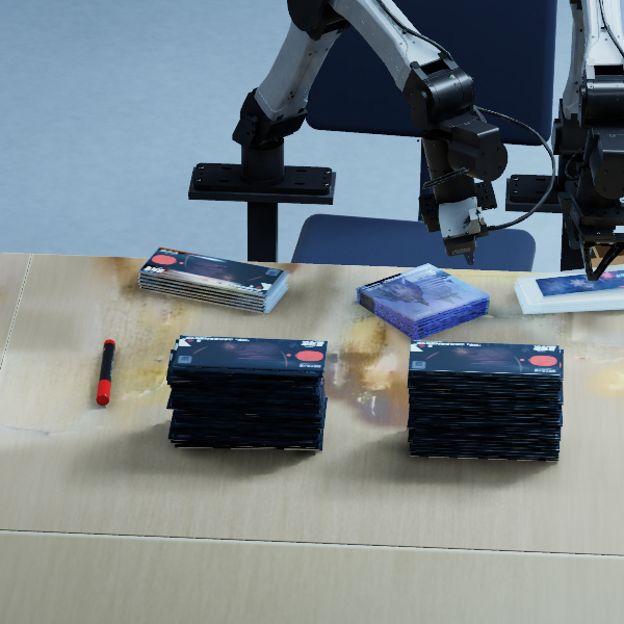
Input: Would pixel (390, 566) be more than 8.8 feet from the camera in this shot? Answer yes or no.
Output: yes
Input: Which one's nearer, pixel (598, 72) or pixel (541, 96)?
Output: Pixel (598, 72) is nearer the lens.
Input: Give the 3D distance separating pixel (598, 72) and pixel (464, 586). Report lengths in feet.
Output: About 2.7 feet apart.
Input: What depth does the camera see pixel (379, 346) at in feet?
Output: Roughly 15.6 feet.
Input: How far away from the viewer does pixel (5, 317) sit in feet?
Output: Close to 15.8 feet.
